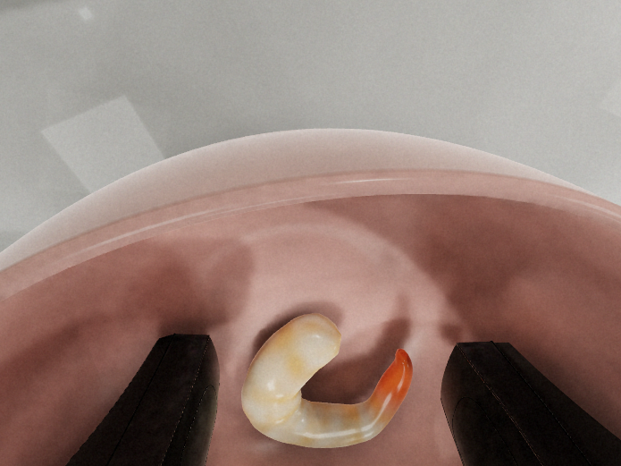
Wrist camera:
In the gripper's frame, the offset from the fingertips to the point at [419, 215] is 2 centimeters to the right, 4 centimeters up and 1 centimeter forward.
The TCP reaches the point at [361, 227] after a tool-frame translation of 1 centimeter to the right, 4 centimeters up and 1 centimeter forward.
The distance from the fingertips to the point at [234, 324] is 3 centimeters.
